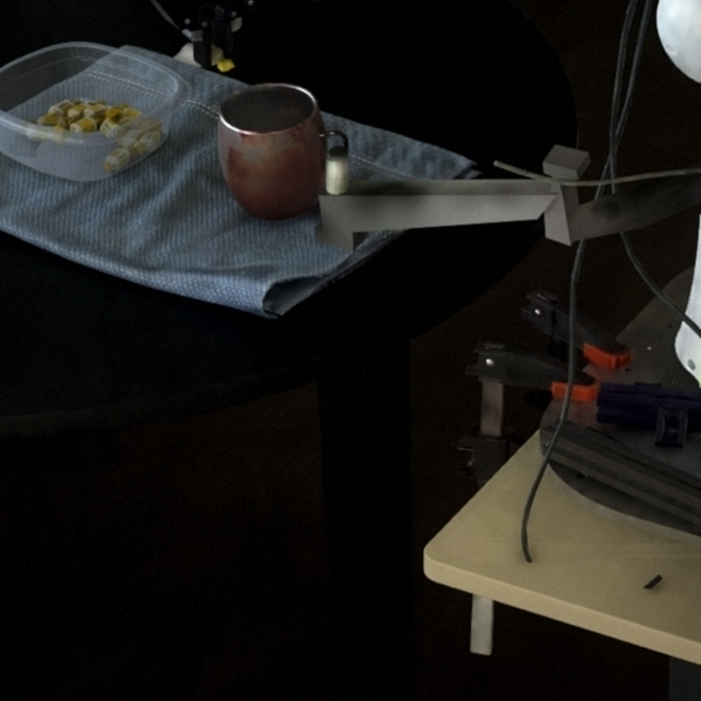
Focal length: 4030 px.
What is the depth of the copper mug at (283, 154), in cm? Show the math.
Real size: about 12.0 cm
Endpoints: (283, 83), (283, 220)
Size in pixels = 220 - 83 = 137 px
Distance from the camera = focal length * real size / size in pixels = 4030 * 12.0 / 137 = 353.0 cm
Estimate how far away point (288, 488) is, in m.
4.530
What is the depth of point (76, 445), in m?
4.621
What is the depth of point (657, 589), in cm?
305.3
